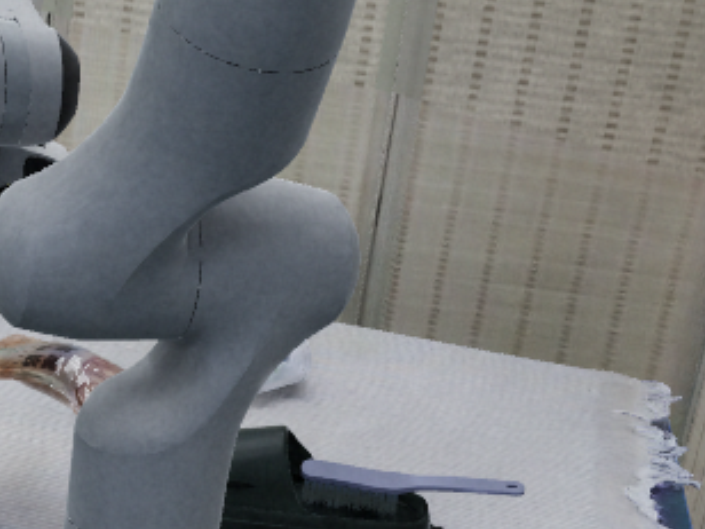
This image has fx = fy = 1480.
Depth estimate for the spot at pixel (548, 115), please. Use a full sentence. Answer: The z-distance from the camera to the spot at pixel (548, 115) is 6.7 feet.
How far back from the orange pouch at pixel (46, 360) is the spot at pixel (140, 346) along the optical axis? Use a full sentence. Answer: The additional distance from the camera to the spot at pixel (140, 346), beyond the orange pouch at pixel (46, 360), is 1.5 feet.
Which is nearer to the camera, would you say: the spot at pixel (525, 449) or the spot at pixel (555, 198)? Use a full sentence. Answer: Looking at the spot at pixel (525, 449) and the spot at pixel (555, 198), the camera sits closer to the spot at pixel (525, 449).
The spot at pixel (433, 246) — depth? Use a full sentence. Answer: The range from the camera to the spot at pixel (433, 246) is 6.9 feet.
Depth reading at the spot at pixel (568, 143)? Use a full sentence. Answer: The range from the camera to the spot at pixel (568, 143) is 6.8 feet.
